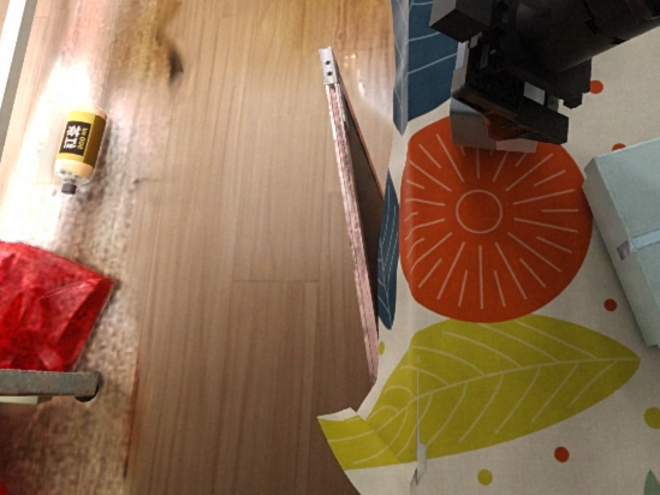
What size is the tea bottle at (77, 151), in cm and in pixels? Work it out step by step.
Physical size: about 21.7 cm
Opposite edges: (67, 194), (90, 104)
Apparent size = sqrt((90 - 67)^2 + (194 - 104)^2) = 93 px
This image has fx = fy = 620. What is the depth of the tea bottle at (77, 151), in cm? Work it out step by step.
Distance = focal length * physical size / apparent size = 620 * 21.7 / 93 = 144.7 cm
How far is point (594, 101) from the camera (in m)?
0.58
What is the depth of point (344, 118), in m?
0.70
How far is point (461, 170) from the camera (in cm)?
57.1
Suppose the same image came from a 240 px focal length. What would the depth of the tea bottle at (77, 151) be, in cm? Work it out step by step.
Distance = focal length * physical size / apparent size = 240 * 21.7 / 93 = 56.0 cm
